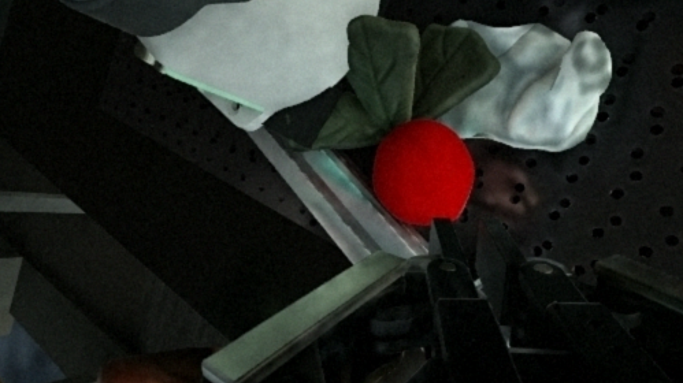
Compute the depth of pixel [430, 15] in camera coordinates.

32.4 centimeters

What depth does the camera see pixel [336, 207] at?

31.9 centimeters

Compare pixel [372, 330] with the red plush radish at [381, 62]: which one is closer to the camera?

Pixel [372, 330]

